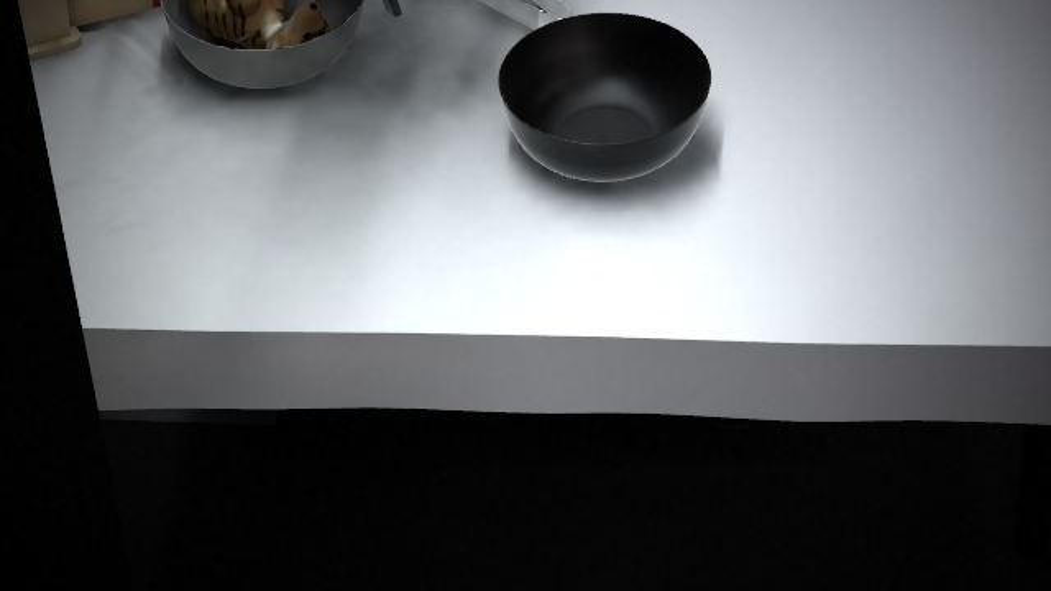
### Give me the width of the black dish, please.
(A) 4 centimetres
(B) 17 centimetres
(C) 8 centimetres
(B)

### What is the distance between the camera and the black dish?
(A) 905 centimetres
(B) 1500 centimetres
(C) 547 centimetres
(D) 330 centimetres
(D)

